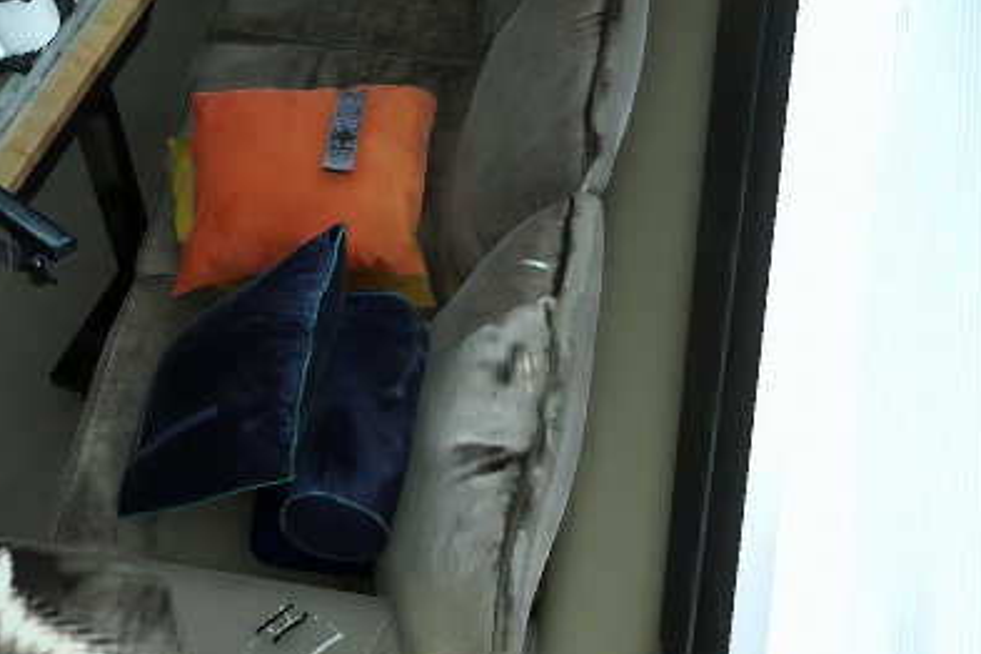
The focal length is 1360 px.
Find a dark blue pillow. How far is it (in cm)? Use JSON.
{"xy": [243, 368], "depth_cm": 192.2}
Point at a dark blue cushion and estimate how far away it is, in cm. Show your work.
Pixel: (285, 525)
Endpoints: (308, 571), (382, 289)
Apparent span = sqrt((382 - 308)^2 + (571 - 289)^2) = 292 px
True span ≈ 43.9 cm
Depth = focal length * true span / apparent span = 1360 * 43.9 / 292 = 204.5 cm
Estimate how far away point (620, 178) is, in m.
2.087
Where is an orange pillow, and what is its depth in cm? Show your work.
Pixel: (265, 200)
Endpoints: (192, 191), (424, 185)
Apparent span = sqrt((424 - 192)^2 + (191 - 185)^2) = 232 px
True span ≈ 38.6 cm
Depth = focal length * true span / apparent span = 1360 * 38.6 / 232 = 226.3 cm
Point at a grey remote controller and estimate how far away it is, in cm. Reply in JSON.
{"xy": [350, 96], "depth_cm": 228.0}
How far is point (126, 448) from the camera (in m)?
2.199
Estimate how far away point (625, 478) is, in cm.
185.3
